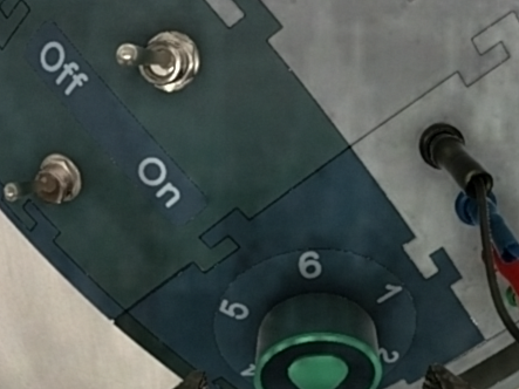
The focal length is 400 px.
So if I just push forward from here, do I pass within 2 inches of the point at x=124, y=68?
No
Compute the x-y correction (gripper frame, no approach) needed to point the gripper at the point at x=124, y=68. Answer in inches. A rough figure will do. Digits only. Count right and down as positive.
-2, -4
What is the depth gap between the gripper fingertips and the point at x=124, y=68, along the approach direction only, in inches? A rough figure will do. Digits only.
1
